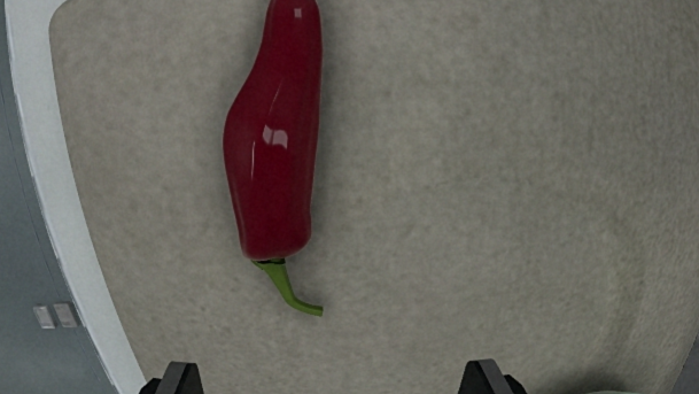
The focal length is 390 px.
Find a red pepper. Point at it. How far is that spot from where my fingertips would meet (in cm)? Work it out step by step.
Where the fingertips would meet: pixel (333, 383), depth: about 10.6 cm
Red pepper: pixel (269, 108), depth: about 15.4 cm
Forward = object depth - fingertip depth = 15.4 - 10.6 = 4.8 cm
Right of the fingertips: about -2.4 cm
Down from the fingertips: about -9.4 cm
Distance = sqrt(forward^2 + right^2 + down^2) = sqrt(4.8^2 + (-2.4)^2 + (-9.4)^2) = 10.8 cm
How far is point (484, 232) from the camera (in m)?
0.205
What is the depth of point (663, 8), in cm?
14.2
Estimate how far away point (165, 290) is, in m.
0.238
